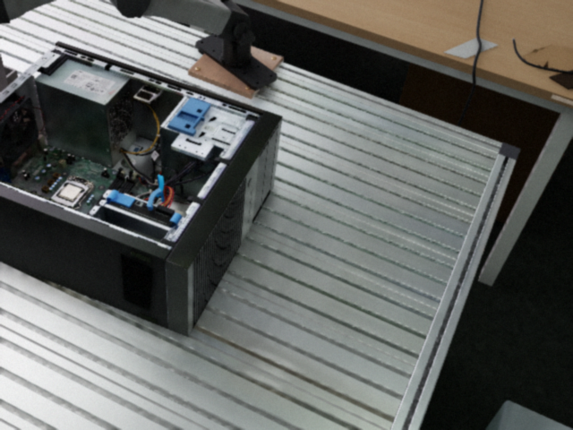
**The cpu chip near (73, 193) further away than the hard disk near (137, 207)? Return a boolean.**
True

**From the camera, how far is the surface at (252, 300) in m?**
I'd estimate 1.15 metres.

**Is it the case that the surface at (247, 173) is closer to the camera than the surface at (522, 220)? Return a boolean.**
True

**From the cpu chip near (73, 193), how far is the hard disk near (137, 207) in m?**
The distance is about 0.24 metres.

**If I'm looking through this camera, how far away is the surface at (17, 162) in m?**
Somewhere near 1.26 metres.

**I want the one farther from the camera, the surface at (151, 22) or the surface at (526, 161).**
The surface at (526, 161) lies farther out.

